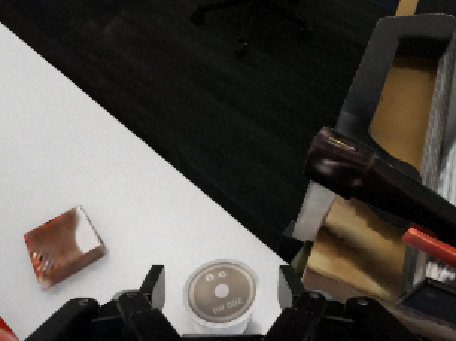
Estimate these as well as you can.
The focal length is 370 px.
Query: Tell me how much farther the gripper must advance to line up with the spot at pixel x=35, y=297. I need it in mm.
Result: ~47mm
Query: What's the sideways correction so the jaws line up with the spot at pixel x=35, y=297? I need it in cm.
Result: Left by 13cm
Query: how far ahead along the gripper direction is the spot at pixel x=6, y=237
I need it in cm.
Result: ~8cm
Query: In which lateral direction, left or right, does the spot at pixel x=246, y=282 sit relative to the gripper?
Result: Right
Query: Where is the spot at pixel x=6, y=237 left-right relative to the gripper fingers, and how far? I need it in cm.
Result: Left by 17cm
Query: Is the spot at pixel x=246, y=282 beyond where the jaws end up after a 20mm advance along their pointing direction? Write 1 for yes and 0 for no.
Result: 0
